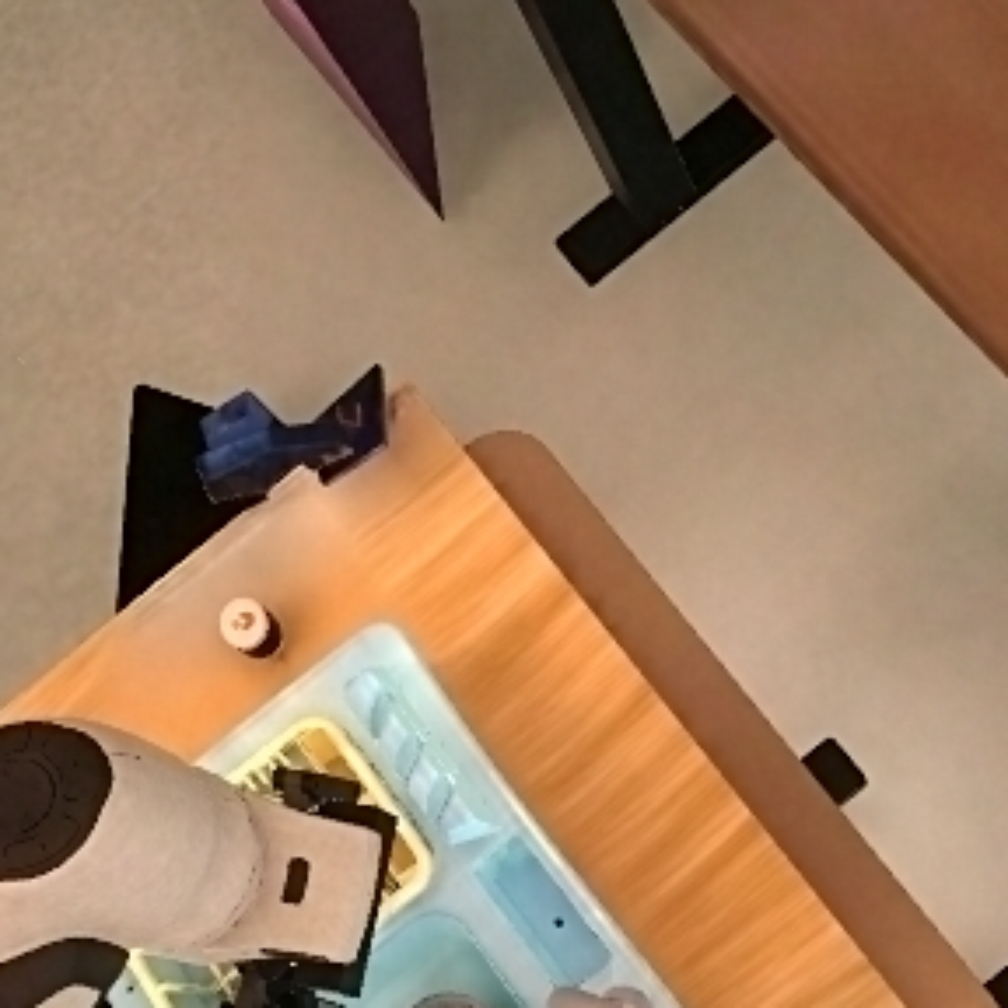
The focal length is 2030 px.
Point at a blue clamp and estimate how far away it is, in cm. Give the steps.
Position in the image: (348, 432)
Edge pixels: (196, 459), (384, 424)
Apparent span = √((384 − 196)² + (459 − 424)²) = 191 px
Real span ≈ 12.7 cm
Distance = focal length × real span / apparent span = 2030 × 12.7 / 191 = 135.0 cm
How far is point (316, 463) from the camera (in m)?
1.319
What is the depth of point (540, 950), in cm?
117.9
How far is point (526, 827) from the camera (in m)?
1.173
